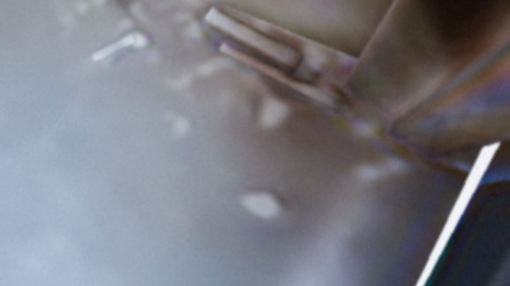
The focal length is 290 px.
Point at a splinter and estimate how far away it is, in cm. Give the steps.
Location: (312, 94)
Edges: (221, 47), (342, 107)
Size in pixels = sqrt((342 - 221)**2 + (107 - 47)**2) = 135 px
True size ~ 12.3 cm
Distance = focal length * true size / size in pixels = 290 * 12.3 / 135 = 26.4 cm
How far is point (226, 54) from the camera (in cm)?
27.5
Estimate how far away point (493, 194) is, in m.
0.227
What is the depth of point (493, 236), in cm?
20.3
